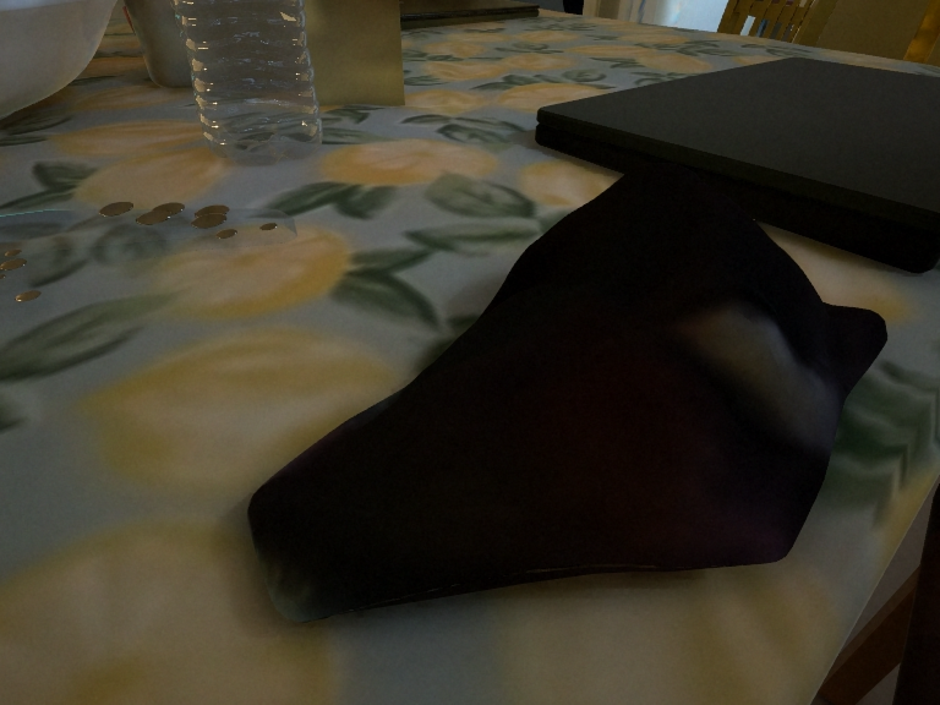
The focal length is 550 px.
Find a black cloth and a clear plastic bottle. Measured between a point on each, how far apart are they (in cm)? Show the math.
Black cloth: pixel (709, 393), depth ≈ 10.7 cm
Clear plastic bottle: pixel (241, 92), depth ≈ 26.1 cm
Difference in the image plane ≈ 20.3 cm
Depth difference = 26.1 - 10.7 = 15.4 cm
Straight-line distance = √(difference in the image plane² + depth difference²) = √(20.3² + 15.4²) = 25.5 cm
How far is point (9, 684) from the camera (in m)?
0.094
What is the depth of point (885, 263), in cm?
22.0
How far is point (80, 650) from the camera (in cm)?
9.9
